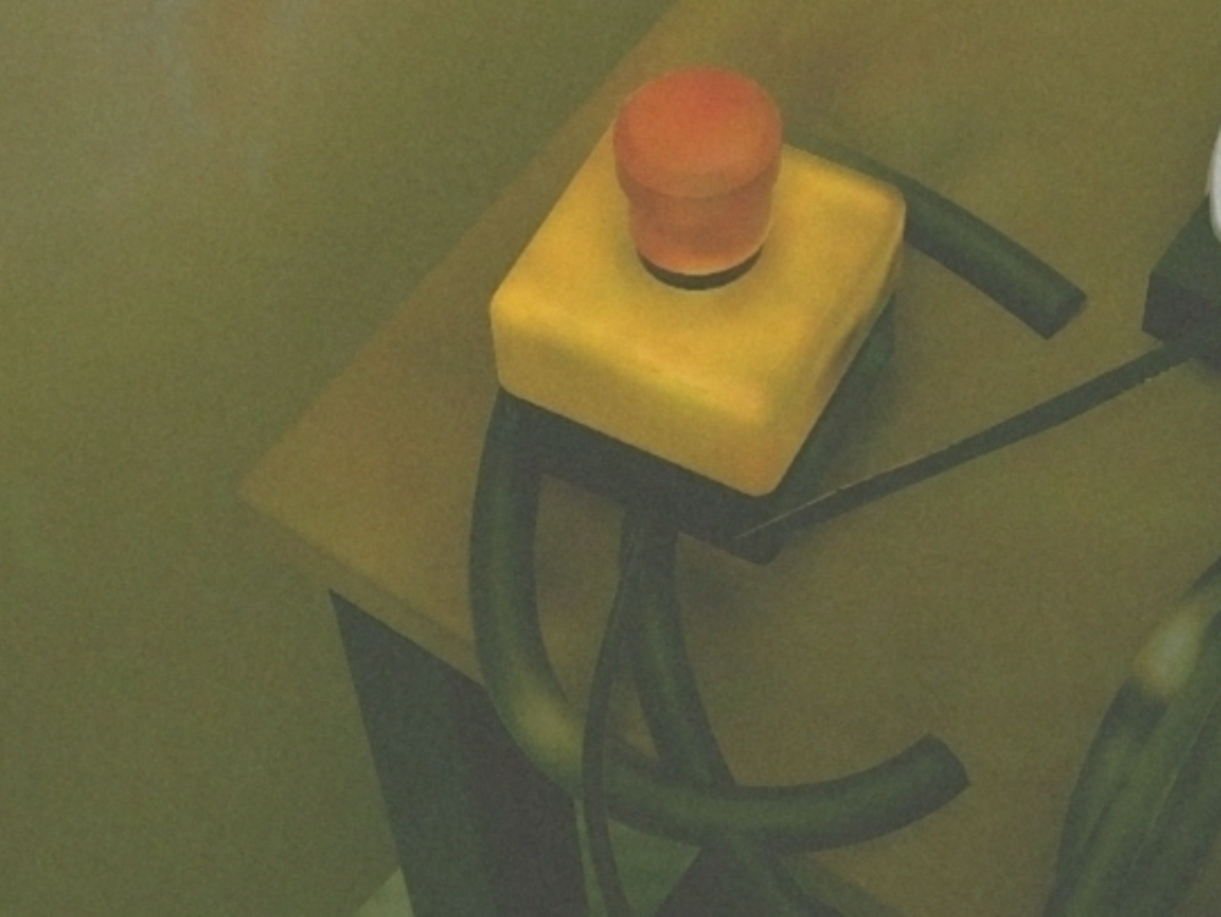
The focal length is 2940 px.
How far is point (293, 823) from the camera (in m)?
1.140
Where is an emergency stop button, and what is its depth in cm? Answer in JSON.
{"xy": [751, 303], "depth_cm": 65.3}
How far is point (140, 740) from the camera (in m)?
1.008
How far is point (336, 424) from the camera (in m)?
0.722
